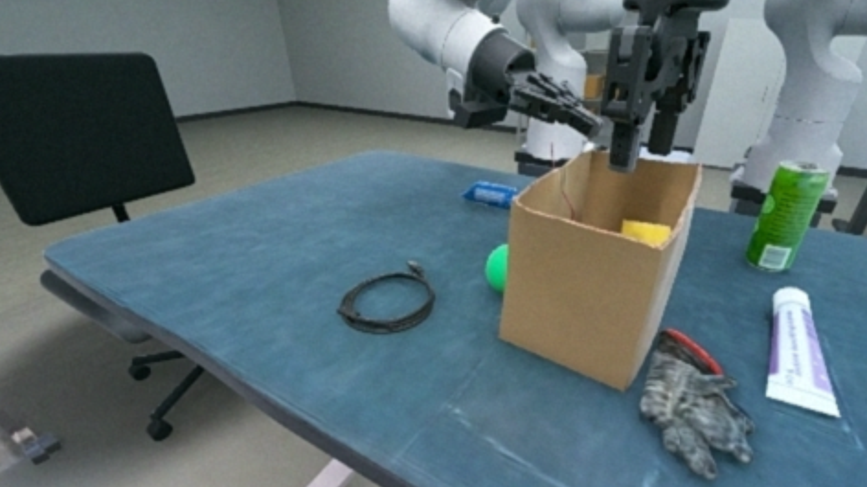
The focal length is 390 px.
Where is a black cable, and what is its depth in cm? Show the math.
Position in the image: (395, 322)
Opposite edges: (345, 323), (430, 284)
Apparent span = √((430 − 345)² + (323 − 284)²) = 94 px
Physical span ≈ 10.6 cm
Distance = focal length × physical span ÷ apparent span = 390 × 10.6 ÷ 94 = 44.0 cm
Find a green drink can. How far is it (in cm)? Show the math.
Position in the image: (787, 206)
Opposite edges: (764, 270), (807, 162)
Apparent span = √((807 − 764)² + (270 − 162)²) = 116 px
Physical span ≈ 14.9 cm
Distance = focal length × physical span ÷ apparent span = 390 × 14.9 ÷ 116 = 50.1 cm
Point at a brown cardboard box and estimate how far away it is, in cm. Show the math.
Position in the image: (561, 307)
Opposite edges: (509, 240), (673, 280)
Apparent span = √((673 − 509)² + (280 − 240)²) = 169 px
Physical span ≈ 15.8 cm
Distance = focal length × physical span ÷ apparent span = 390 × 15.8 ÷ 169 = 36.5 cm
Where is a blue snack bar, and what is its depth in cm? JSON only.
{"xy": [495, 192], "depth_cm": 72.4}
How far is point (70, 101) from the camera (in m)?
1.05
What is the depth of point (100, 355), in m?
1.43
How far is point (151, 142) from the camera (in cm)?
122.9
